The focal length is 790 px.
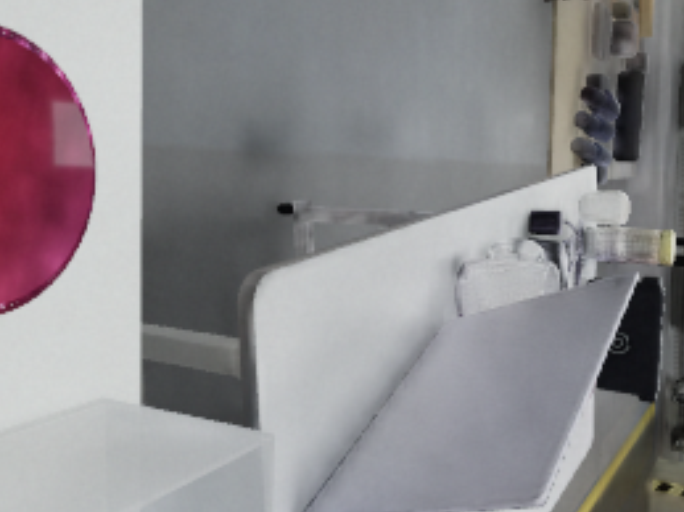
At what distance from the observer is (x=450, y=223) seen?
974 millimetres

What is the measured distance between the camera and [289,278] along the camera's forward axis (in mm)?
659

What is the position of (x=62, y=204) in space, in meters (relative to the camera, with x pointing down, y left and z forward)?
(-0.007, 0.039, 0.104)

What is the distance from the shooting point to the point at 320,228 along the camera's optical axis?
205.5cm

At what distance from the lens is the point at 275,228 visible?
6.127ft

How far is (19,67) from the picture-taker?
0.315ft

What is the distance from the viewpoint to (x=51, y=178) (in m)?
0.102

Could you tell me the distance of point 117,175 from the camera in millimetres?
332

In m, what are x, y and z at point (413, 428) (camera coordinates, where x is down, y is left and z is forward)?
(0.155, -0.059, 0.736)

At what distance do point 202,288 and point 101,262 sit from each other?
132.3 centimetres

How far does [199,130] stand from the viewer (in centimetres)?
159.0

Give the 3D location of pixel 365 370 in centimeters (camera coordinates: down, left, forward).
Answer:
(11.2, -1.8, 79.7)

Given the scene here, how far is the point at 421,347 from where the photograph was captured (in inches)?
36.15
